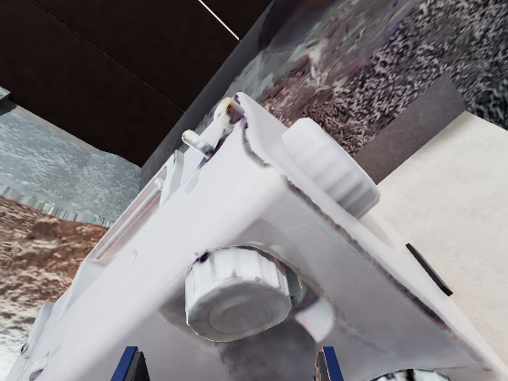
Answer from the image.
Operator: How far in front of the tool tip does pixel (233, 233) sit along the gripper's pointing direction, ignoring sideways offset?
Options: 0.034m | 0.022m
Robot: 0.034m
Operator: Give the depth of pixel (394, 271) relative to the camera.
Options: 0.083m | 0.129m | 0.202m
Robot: 0.129m
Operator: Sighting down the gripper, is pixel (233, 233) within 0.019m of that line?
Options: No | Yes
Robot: No
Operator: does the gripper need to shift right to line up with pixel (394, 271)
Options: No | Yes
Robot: Yes
